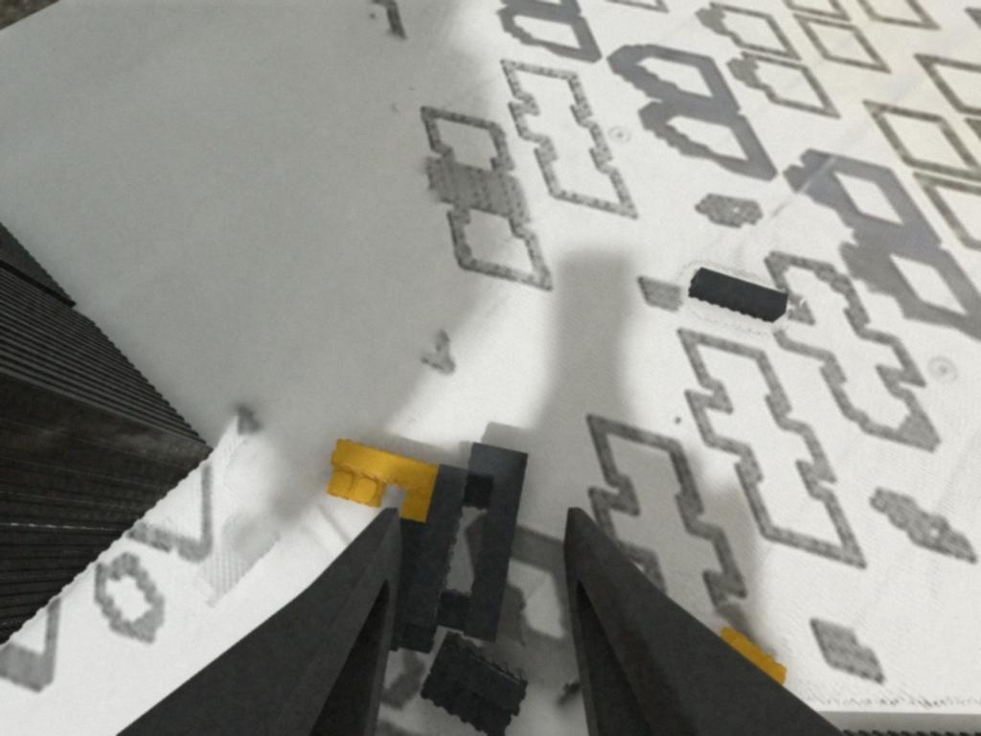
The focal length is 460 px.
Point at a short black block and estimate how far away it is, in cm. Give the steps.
Position in the image: (478, 701)
Edges: (433, 662), (519, 710)
Span in pixels = sqrt((519 - 433)^2 + (710 - 662)^2) = 98 px
Actual span ≈ 2.2 cm
Distance = focal length * actual span / span in pixels = 460 * 2.2 / 98 = 10.3 cm
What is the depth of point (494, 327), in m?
0.154
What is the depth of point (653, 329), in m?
0.154
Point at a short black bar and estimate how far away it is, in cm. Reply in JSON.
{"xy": [749, 303], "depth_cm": 15.1}
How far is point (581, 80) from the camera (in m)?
0.198
